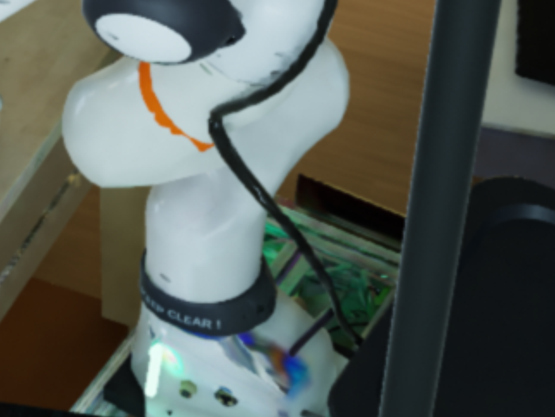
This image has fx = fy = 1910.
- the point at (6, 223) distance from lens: 2.05 metres
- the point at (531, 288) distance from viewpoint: 1.71 metres
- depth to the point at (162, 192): 1.73 metres
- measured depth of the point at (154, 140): 1.58 metres
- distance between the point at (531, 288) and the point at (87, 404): 0.46 metres
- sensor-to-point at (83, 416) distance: 1.33 metres
